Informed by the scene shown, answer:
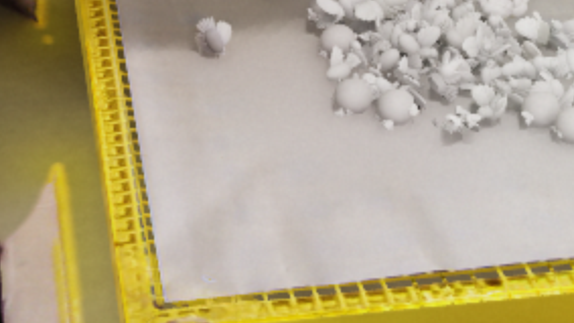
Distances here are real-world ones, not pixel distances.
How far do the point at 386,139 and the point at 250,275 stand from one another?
0.680 feet

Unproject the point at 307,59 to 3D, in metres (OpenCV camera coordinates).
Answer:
(0.016, -0.080, 1.796)

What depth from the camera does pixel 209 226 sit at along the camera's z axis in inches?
62.66

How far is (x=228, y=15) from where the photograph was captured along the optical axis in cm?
185.4

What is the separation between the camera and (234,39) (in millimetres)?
1820

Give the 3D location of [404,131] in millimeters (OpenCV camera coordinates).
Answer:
(88, -23, 1706)

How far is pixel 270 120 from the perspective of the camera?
171.5 centimetres

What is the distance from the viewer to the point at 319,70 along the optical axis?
5.849ft

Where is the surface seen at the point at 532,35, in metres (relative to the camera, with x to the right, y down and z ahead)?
(0.194, -0.100, 1.797)

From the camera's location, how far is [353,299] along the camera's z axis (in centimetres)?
150.6

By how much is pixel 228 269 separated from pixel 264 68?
27.6cm

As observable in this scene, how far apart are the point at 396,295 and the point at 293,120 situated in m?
0.248

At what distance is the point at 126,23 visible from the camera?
182.5cm

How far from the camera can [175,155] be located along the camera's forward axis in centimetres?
166.4

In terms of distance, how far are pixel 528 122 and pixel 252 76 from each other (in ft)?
0.732

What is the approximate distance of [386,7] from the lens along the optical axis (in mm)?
1827
